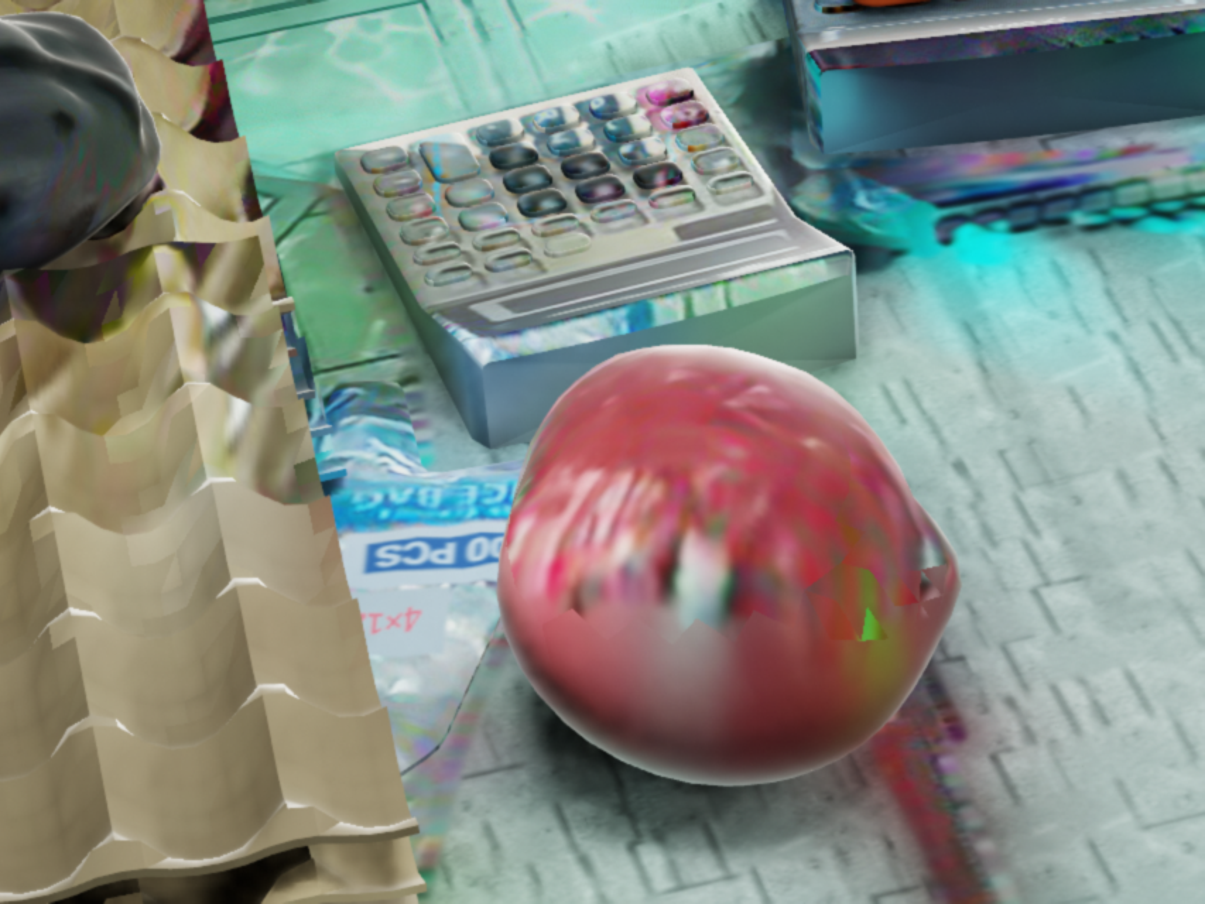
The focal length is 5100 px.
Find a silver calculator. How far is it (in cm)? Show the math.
Position in the image: (534, 263)
Edges: (402, 303), (789, 208)
Apparent span = √((789 − 402)² + (303 − 208)²) = 398 px
Physical span ≈ 14.0 cm
Distance = focal length × physical span / apparent span = 5100 × 14.0 / 398 = 179.4 cm
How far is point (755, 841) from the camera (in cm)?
154.1
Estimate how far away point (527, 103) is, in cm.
187.4
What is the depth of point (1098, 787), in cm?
154.8
